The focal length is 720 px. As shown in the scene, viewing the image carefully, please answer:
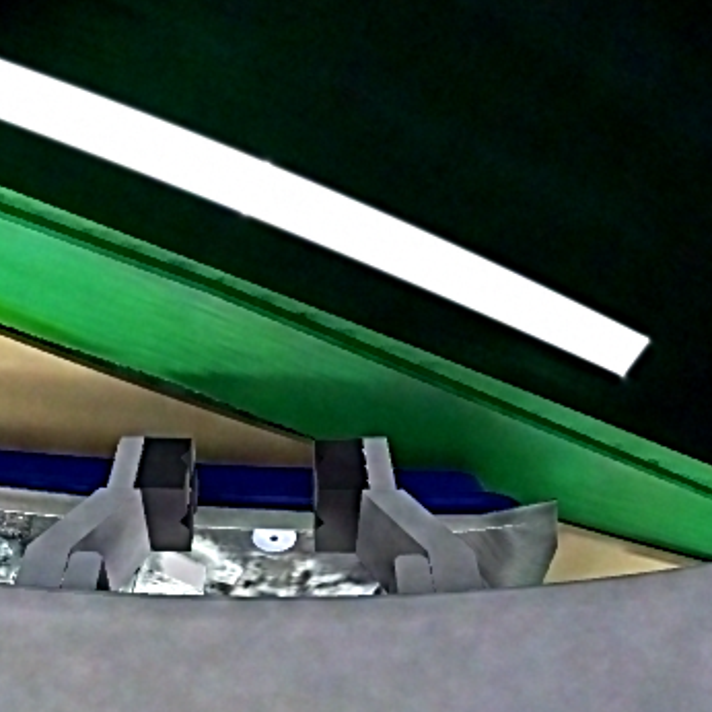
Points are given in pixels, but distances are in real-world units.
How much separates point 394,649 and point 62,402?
0.171 meters

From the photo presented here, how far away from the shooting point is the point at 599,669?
89mm

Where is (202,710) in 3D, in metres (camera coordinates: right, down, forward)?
(-0.018, 0.045, 0.081)

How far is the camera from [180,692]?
83 millimetres

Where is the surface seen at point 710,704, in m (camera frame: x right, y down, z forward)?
(0.049, 0.048, 0.083)

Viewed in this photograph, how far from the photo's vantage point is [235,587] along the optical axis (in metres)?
0.278

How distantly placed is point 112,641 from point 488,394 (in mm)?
184

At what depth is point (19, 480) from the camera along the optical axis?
0.685 ft

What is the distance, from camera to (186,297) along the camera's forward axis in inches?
8.33

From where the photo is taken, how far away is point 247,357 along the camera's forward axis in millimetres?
225

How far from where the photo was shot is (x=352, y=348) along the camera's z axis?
0.751 ft

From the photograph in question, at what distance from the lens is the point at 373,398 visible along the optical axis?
23.9cm

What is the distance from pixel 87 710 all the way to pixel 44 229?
0.154 m

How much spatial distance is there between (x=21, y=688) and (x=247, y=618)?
3.2 centimetres

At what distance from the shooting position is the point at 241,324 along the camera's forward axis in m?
0.219

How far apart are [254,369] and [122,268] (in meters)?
0.053

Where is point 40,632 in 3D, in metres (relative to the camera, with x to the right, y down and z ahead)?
(-0.042, 0.039, 0.087)

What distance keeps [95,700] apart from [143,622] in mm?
14
